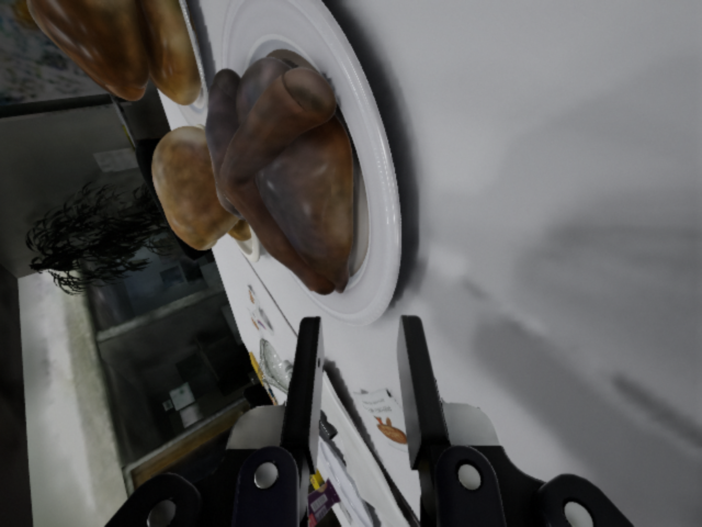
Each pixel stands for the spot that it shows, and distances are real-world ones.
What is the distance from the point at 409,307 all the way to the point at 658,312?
93 mm

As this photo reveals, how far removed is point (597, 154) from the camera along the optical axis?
0.224 feet

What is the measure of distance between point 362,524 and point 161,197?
1.832ft

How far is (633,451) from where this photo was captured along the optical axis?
0.088 meters

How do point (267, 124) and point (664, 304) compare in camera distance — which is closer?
point (664, 304)

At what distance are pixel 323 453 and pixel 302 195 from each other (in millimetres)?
553

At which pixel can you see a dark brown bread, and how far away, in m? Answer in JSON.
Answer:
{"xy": [287, 175], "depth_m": 0.143}

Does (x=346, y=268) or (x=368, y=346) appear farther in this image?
(x=368, y=346)

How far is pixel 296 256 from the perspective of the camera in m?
0.173

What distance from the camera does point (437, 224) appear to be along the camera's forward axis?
11.6 centimetres

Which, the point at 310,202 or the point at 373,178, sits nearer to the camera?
the point at 373,178

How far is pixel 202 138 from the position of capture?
0.254m

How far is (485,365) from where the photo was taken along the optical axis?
0.125m

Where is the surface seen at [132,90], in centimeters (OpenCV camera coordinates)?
(-17.8, -14.0, 24.9)

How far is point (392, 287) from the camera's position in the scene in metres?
0.137

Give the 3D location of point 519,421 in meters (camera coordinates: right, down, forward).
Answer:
(0.066, 0.062, 0.121)

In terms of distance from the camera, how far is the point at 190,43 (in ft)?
0.807

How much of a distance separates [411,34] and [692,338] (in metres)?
0.106
